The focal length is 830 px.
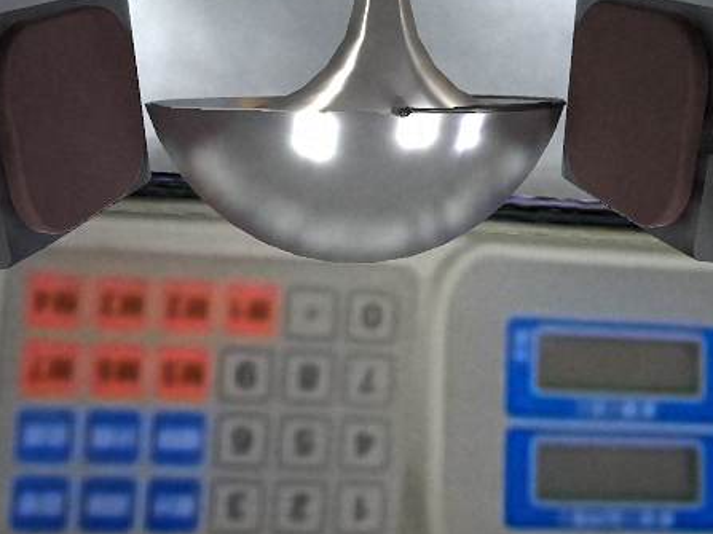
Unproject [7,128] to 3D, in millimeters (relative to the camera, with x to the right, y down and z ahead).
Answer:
(-45, -18, 108)

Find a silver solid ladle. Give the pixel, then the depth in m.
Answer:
(415, 145), 0.116 m

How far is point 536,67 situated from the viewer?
0.244 metres

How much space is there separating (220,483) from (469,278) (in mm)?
93

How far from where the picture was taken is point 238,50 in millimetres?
234

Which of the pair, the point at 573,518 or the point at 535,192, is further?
the point at 535,192

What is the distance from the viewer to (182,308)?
0.237 m

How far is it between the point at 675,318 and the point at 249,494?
0.139 m

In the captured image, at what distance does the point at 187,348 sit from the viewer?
0.776 feet

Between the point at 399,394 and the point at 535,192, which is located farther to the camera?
the point at 535,192

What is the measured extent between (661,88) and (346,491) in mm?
162

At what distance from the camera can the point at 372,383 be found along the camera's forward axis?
0.242 meters

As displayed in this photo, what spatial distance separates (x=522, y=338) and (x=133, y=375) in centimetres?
11.3

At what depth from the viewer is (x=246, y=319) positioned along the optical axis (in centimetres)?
23.9

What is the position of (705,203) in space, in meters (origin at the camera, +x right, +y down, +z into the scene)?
(0.046, -0.008, 0.109)

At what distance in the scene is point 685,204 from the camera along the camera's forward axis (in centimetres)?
11.2

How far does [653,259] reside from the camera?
10.03 inches

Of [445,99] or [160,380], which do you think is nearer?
[445,99]
